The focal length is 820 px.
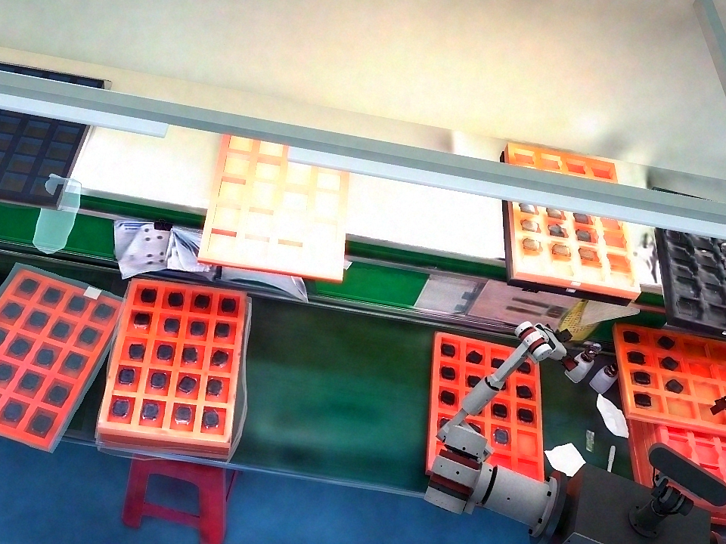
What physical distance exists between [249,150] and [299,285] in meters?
0.45

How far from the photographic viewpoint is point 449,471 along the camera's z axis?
1.72 metres

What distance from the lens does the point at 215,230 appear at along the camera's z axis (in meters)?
2.06

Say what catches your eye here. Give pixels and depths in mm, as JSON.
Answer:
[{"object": "orange tray", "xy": [35, 335], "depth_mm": 2274}]

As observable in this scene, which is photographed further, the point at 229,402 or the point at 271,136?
the point at 229,402

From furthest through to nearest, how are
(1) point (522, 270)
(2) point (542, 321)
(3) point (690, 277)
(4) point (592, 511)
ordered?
1. (2) point (542, 321)
2. (3) point (690, 277)
3. (1) point (522, 270)
4. (4) point (592, 511)

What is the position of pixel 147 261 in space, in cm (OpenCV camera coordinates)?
(-65.5, -3.3, 246.3)

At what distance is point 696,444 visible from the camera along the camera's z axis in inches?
92.85

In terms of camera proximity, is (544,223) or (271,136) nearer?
(271,136)

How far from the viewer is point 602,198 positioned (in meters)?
1.63

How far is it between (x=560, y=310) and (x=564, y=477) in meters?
0.91

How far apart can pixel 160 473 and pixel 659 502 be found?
155.0cm

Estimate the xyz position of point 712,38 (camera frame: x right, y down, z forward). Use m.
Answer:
(0.846, -0.567, 2.026)

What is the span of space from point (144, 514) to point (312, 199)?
1318mm

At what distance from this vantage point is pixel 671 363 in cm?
247.7

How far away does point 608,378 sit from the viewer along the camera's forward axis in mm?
2568

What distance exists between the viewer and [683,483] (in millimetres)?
1553

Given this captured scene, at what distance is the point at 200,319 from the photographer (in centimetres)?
235.1
